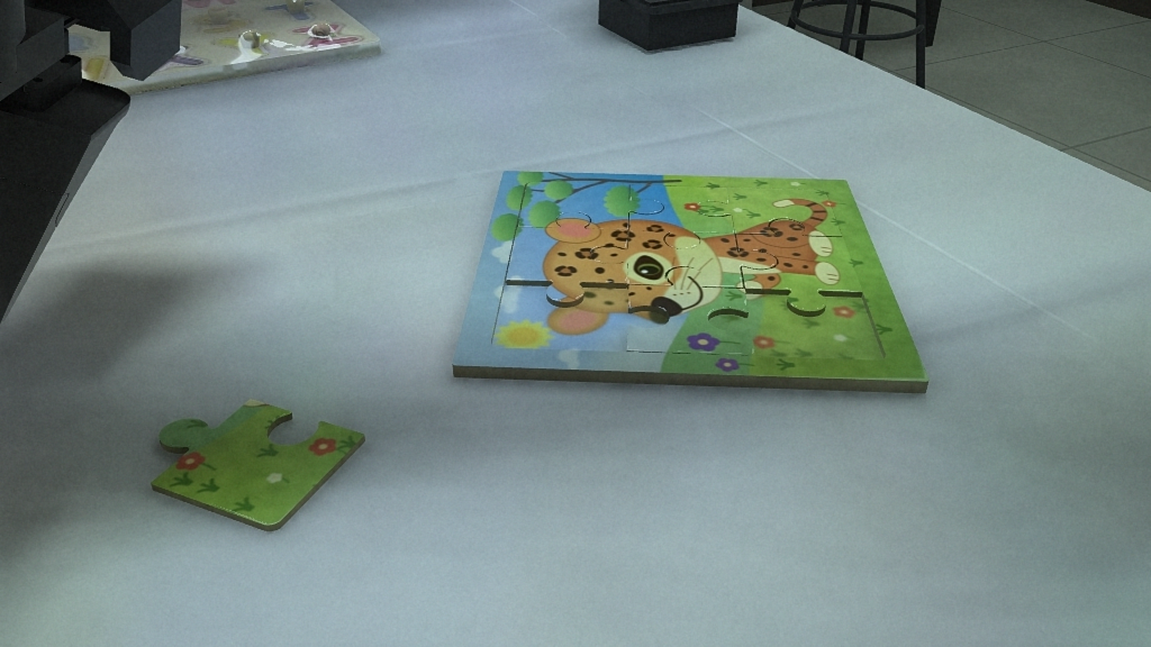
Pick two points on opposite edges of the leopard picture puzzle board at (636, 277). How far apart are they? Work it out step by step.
True size ~ 14.4 cm
Edge pixels: (476, 272), (891, 287)
Size in pixels = sqrt((891 - 476)**2 + (287 - 272)**2) = 415 px
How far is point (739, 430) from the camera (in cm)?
29.1
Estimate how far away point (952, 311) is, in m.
0.346
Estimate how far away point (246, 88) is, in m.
0.527
